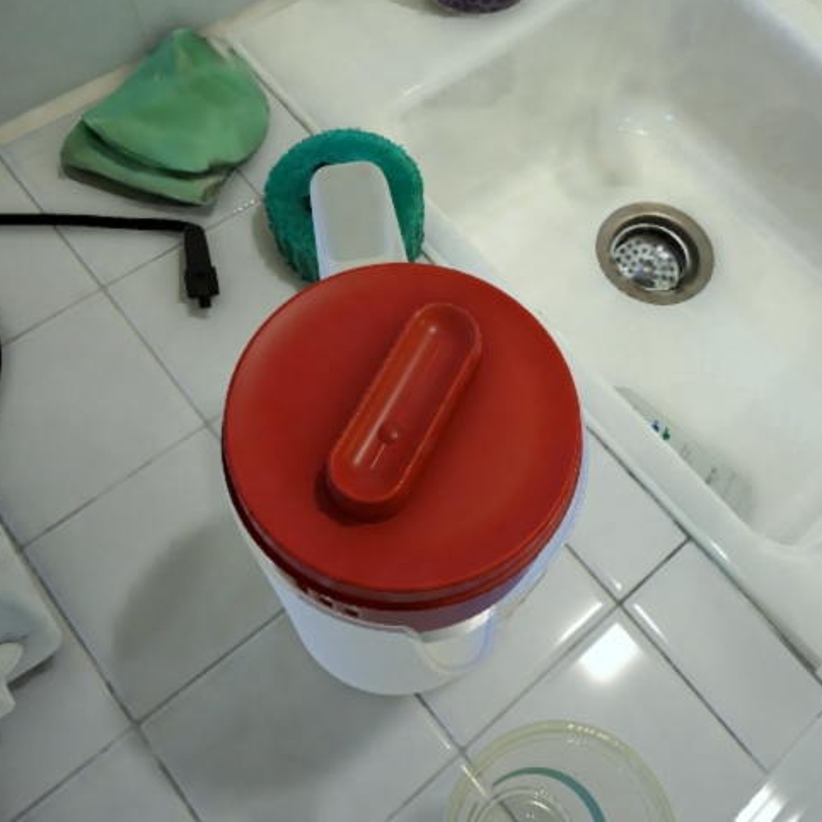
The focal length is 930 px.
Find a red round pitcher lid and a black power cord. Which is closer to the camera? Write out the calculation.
Red round pitcher lid: pixel (352, 480), depth ≈ 28.3 cm
Black power cord: pixel (195, 249), depth ≈ 55.0 cm
Comparison: 28.3 < 55.0
Answer: red round pitcher lid
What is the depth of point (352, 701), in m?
0.47
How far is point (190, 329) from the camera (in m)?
0.55
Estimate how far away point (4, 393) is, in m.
0.52
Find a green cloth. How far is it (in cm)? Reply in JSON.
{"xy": [145, 121], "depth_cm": 58.2}
